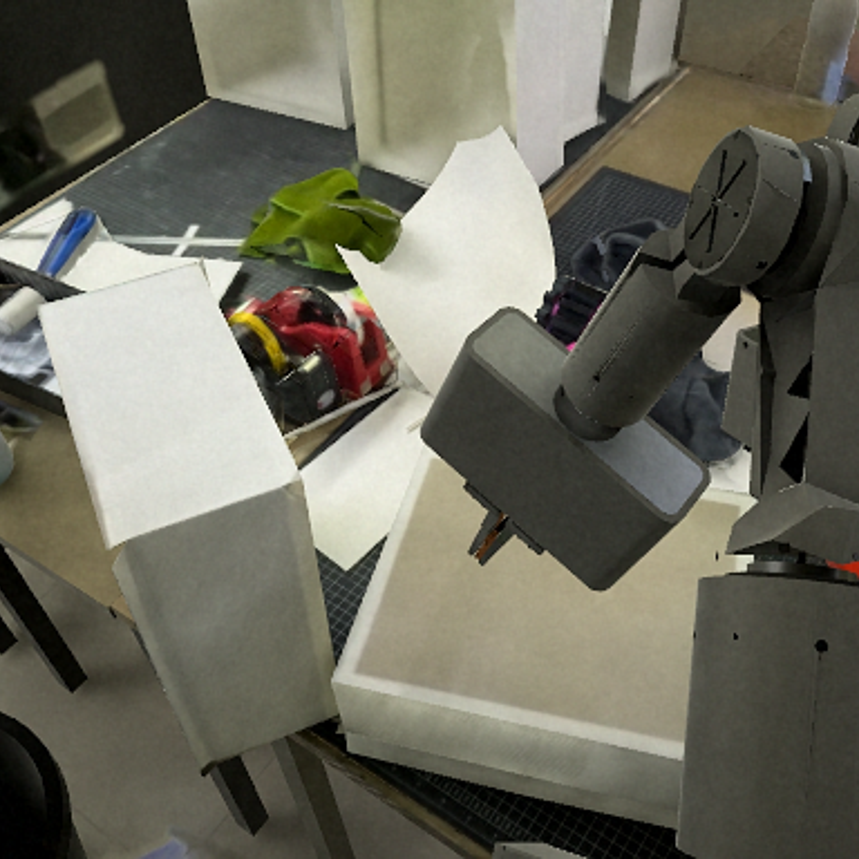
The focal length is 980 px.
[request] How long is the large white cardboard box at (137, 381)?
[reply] 0.394 m
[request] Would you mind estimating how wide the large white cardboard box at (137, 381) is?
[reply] 0.126 m
